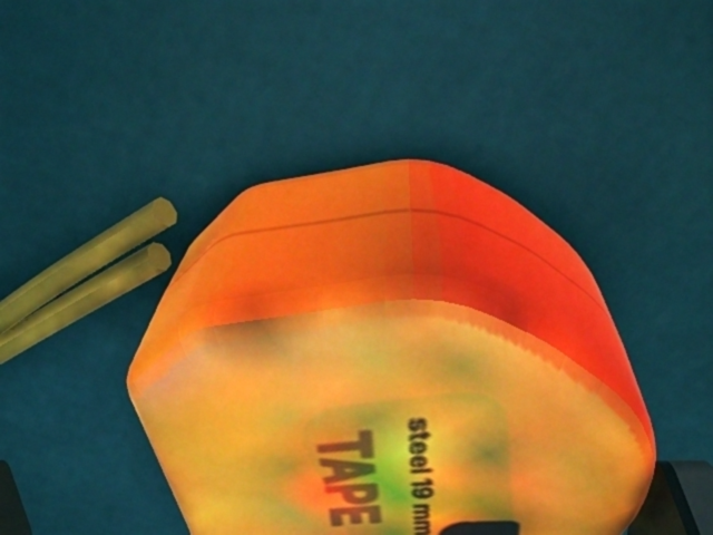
if the hand moves 0.04m straight ahead, does it still fall short of pixel (531, 39)
No
what sideways move puts the gripper in line with pixel (15, 83) in m?
Roughly 0.043m left.
Should the hand be moved left or right to match up with pixel (531, 39)?
My answer: right.
fingertips to pixel (15, 83), forward component along the tool axis only in m?
0.027m more.
